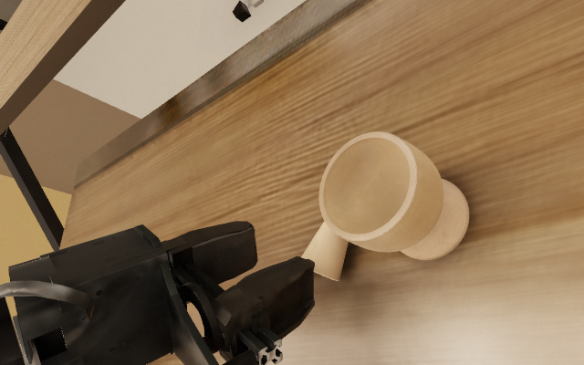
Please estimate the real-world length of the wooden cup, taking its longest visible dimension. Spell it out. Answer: Seventy-one millimetres
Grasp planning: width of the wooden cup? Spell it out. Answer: Forty-four millimetres
